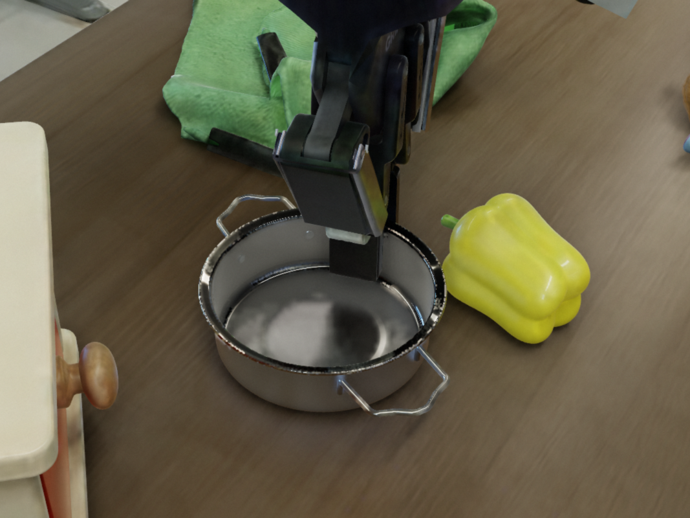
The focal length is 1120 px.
- further back: the spot at pixel x=614, y=188 or the steel pot near x=380, y=335: The spot at pixel x=614, y=188
- the spot at pixel x=394, y=315 distance from lens: 48.1 cm
- nearest to cam (the spot at pixel x=595, y=39|the spot at pixel x=233, y=254): The spot at pixel x=233, y=254
- range the yellow bell pepper near x=486, y=244 to the steel pot near x=380, y=335: 5.9 cm
